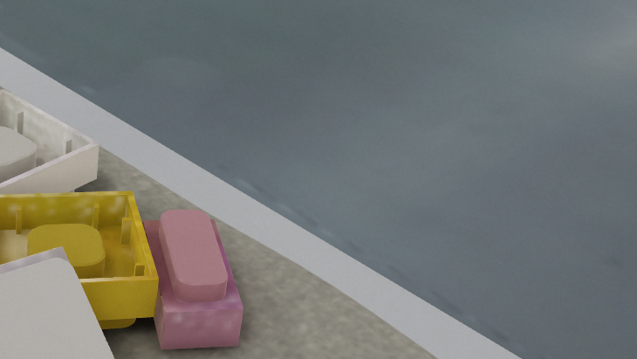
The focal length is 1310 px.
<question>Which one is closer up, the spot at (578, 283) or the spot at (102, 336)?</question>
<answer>the spot at (102, 336)</answer>
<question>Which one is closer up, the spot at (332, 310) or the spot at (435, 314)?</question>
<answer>the spot at (332, 310)</answer>
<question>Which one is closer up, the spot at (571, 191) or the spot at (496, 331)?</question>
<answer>the spot at (496, 331)</answer>
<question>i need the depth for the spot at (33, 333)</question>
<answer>22.5 centimetres</answer>
